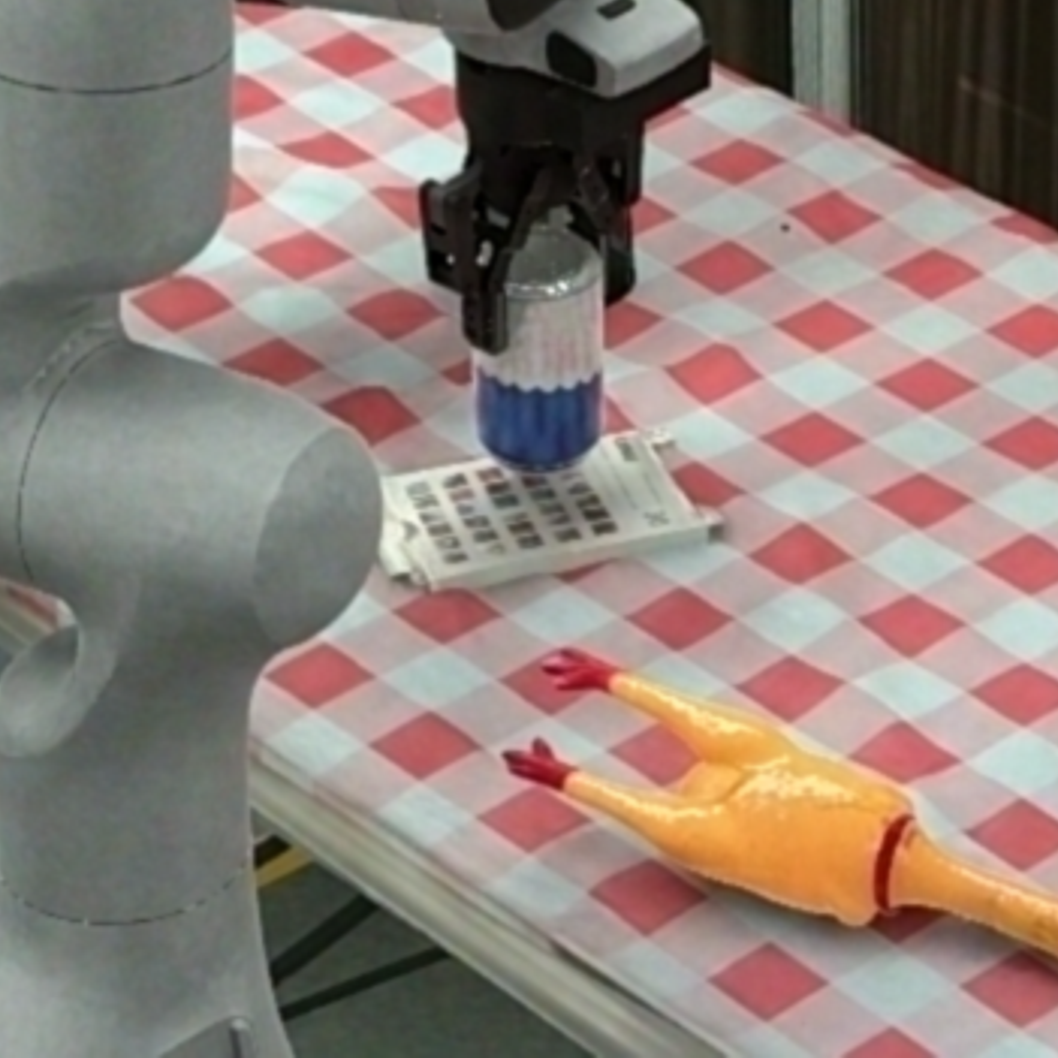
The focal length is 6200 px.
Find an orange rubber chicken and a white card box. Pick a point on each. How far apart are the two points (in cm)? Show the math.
Orange rubber chicken: at (872, 848), depth ≈ 281.5 cm
White card box: at (513, 525), depth ≈ 311.1 cm
Gap in the image plane ≈ 21.7 cm
Depth gap = 311.1 - 281.5 = 29.6 cm
Distance = √(gap in the image plane² + depth gap²) = √(21.7² + 29.6²) = 36.7 cm
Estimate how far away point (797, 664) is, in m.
3.018
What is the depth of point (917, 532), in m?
3.124
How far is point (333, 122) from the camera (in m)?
3.489
